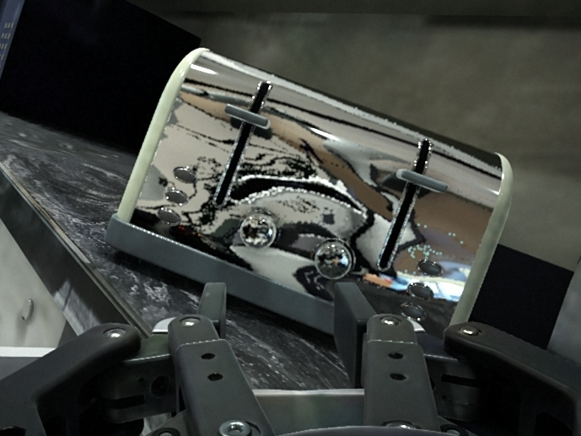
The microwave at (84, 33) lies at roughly 44.0 in from the camera.
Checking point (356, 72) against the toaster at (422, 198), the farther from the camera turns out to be point (356, 72).
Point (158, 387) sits 5.0 in from the camera.
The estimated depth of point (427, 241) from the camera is 14.0 in.
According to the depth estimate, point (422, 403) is 3.5 in from the camera.
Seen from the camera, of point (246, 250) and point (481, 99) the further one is point (481, 99).
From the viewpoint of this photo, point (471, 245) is 14.0 in away.
